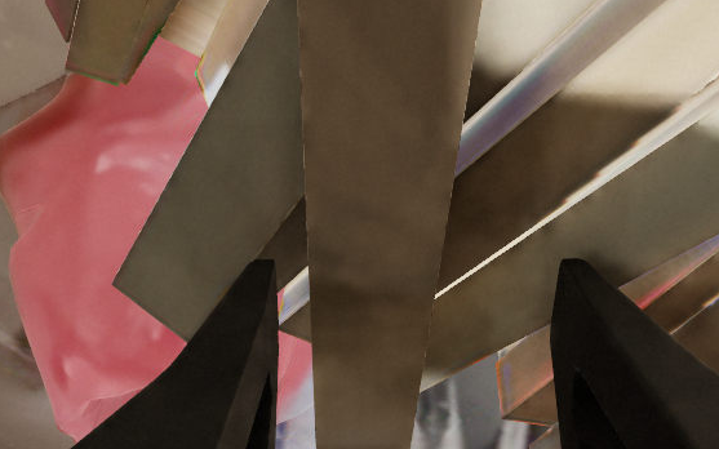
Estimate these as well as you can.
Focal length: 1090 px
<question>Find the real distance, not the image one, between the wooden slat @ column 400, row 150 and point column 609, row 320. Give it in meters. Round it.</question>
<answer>about 0.03 m</answer>
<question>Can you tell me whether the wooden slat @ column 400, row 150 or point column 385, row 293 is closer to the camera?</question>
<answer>the wooden slat @ column 400, row 150</answer>
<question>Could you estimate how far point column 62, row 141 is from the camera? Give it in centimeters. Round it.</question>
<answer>about 79 cm</answer>
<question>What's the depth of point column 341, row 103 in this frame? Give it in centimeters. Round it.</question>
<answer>about 11 cm</answer>
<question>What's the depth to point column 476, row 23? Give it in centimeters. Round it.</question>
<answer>about 10 cm</answer>
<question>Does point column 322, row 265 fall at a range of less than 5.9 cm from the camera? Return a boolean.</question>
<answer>false</answer>
